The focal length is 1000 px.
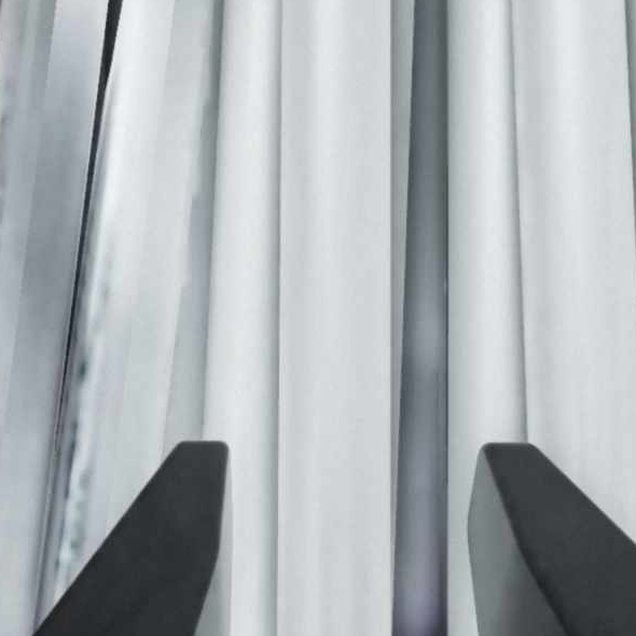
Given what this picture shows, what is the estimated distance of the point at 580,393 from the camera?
0.111m

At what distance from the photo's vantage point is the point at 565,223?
0.375 ft

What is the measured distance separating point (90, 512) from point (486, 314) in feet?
0.174

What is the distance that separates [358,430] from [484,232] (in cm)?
3.1

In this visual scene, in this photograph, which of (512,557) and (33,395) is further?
(33,395)

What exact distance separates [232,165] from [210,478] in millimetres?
63

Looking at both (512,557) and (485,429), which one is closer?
(512,557)

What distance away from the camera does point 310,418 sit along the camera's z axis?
0.110 meters

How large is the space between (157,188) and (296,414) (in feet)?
0.112

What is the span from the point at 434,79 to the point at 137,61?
0.130 feet

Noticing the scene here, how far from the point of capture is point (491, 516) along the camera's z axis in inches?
2.93

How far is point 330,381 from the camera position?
11.0cm

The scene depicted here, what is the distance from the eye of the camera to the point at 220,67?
132 mm

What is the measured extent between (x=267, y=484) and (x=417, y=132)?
0.051 m

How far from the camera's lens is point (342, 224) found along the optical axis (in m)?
0.112

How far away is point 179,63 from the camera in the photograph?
0.127 meters

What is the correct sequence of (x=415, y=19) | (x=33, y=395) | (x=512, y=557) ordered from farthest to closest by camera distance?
(x=415, y=19), (x=33, y=395), (x=512, y=557)

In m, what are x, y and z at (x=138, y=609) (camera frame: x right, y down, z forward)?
(-0.011, 0.017, 0.058)

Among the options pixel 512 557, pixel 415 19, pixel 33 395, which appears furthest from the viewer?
pixel 415 19

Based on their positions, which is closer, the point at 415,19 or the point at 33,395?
the point at 33,395

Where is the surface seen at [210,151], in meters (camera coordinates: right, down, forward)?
(-0.014, -0.022, 0.131)

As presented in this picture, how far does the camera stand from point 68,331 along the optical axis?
12.2 cm

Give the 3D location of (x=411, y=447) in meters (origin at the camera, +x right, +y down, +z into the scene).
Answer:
(0.012, 0.017, 0.131)
